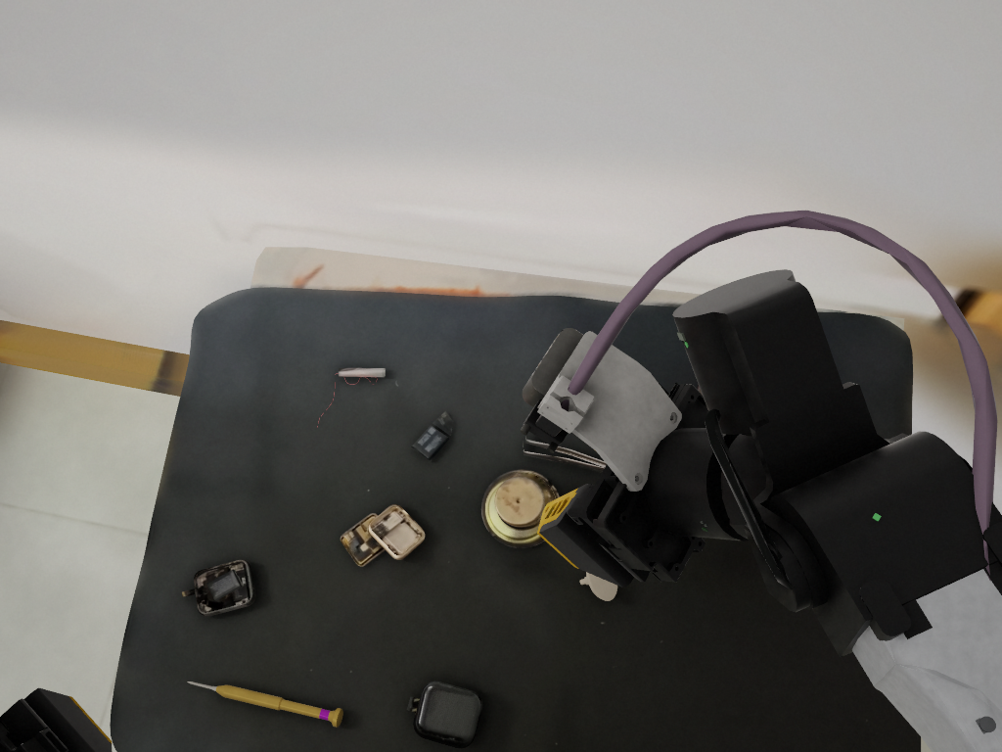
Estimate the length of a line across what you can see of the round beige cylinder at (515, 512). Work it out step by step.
Physical size ~ 6.4 cm
Edges: (504, 544), (530, 471)
Size in the image = sqrt((530 - 504)**2 + (544 - 471)**2) = 77 px
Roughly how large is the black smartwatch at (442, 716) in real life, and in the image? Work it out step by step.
Physical size ~ 4.2 cm
Edges: (435, 742), (451, 685)
Size in the image = sqrt((451 - 435)**2 + (742 - 685)**2) = 59 px
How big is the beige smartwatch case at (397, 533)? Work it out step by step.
Physical size ~ 4.1 cm
Edges: (379, 514), (413, 550)
Size in the image = sqrt((413 - 379)**2 + (550 - 514)**2) = 50 px
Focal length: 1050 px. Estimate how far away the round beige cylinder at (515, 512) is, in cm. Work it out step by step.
Distance = focal length * physical size / size in the image = 1050 * 6.4 / 77 = 87.3 cm
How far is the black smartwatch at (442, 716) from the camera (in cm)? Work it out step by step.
Distance = focal length * physical size / size in the image = 1050 * 4.2 / 59 = 74.7 cm
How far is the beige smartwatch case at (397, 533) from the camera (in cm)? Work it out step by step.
Distance = focal length * physical size / size in the image = 1050 * 4.1 / 50 = 86.1 cm
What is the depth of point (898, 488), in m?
0.403
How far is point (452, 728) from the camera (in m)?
0.788
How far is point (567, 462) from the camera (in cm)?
87.0
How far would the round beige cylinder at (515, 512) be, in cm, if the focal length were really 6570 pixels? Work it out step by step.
Distance = focal length * physical size / size in the image = 6570 * 6.4 / 77 = 546.1 cm
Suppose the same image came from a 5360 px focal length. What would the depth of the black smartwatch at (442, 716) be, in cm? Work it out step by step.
Distance = focal length * physical size / size in the image = 5360 * 4.2 / 59 = 381.6 cm
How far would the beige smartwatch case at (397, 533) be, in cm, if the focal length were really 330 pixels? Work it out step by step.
Distance = focal length * physical size / size in the image = 330 * 4.1 / 50 = 27.1 cm
